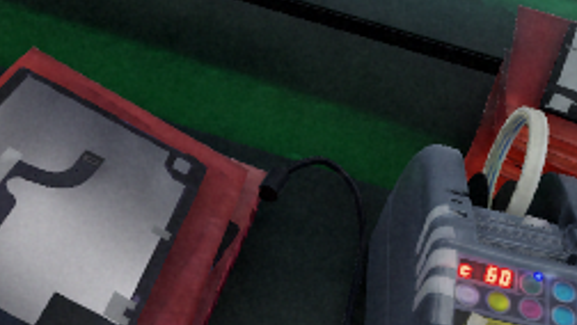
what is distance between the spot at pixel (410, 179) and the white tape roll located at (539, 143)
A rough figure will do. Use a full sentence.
The Euclidean distance from the spot at pixel (410, 179) to the white tape roll located at (539, 143) measures 4 inches.
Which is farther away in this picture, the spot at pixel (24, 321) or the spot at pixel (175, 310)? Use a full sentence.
From the camera's viewpoint, the farther of the spot at pixel (24, 321) and the spot at pixel (175, 310) is the spot at pixel (175, 310).
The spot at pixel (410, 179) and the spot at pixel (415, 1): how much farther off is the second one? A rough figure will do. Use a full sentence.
The front-to-back separation from the spot at pixel (410, 179) back to the spot at pixel (415, 1) is 21 inches.
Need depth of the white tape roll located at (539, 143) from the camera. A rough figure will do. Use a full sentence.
Seen from the camera, the white tape roll located at (539, 143) lies at a depth of 20 inches.
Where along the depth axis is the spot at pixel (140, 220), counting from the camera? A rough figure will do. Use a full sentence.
The z-distance from the camera to the spot at pixel (140, 220) is 20 inches.
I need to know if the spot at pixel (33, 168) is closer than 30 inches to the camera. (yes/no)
Yes.
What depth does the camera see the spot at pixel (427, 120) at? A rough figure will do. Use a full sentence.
The distance from the camera to the spot at pixel (427, 120) is 34 inches.
